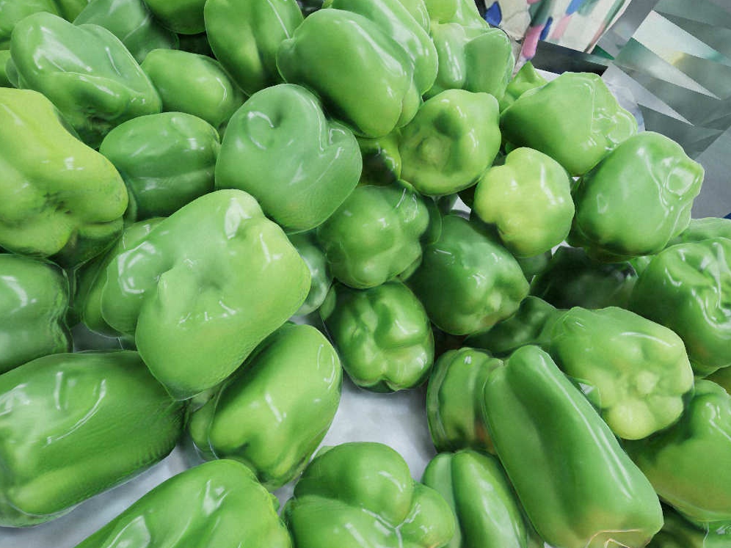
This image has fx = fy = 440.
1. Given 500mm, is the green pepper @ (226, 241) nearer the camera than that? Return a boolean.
true
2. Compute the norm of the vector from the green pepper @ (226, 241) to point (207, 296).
about 30mm
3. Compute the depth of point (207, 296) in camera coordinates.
about 225mm
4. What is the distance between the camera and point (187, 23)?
about 380mm
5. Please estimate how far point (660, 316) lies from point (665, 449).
about 83mm
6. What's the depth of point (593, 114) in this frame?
about 343mm
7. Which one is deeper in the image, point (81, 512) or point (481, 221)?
point (481, 221)
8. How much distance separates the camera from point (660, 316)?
about 290mm
